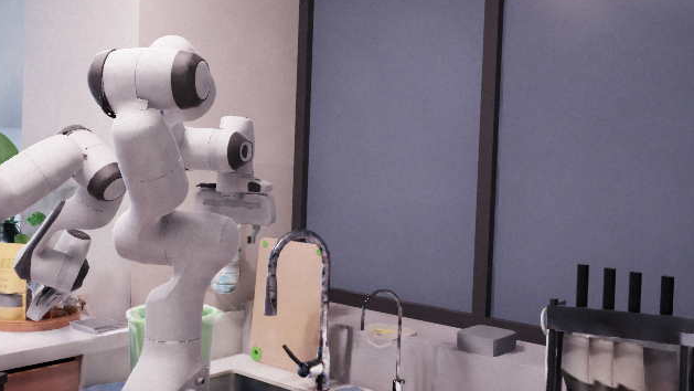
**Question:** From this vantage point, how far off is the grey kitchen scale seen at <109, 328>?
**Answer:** ~6.9ft

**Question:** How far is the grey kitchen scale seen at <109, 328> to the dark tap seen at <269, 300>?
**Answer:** ~1.6ft

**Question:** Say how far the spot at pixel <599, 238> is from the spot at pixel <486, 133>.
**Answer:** ~1.4ft

